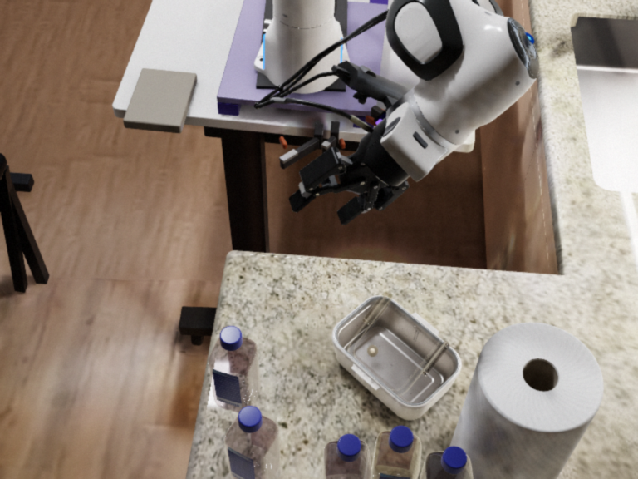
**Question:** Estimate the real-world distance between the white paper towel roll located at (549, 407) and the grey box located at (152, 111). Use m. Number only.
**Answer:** 0.96

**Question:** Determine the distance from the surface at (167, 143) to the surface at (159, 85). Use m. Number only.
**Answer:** 1.21

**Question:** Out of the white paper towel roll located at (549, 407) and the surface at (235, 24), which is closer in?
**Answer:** white paper towel roll located at (549, 407)

